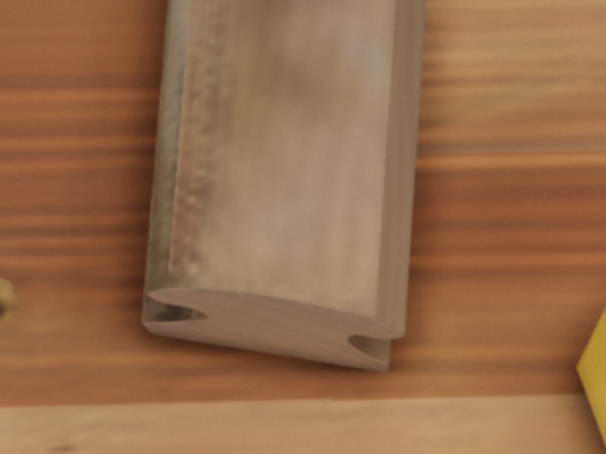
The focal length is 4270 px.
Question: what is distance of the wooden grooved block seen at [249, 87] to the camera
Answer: 525 mm

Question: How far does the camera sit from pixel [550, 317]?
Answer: 552 mm

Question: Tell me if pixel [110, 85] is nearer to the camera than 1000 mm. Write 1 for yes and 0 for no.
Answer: 1

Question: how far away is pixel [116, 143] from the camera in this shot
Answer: 555 mm

